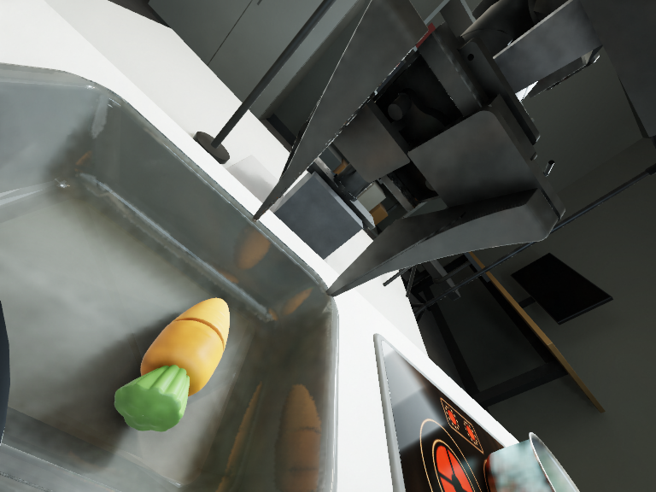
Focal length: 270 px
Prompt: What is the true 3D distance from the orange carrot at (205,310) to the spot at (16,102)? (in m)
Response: 0.140

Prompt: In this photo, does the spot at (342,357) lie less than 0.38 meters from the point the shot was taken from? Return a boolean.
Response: true

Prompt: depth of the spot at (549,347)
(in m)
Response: 1.365

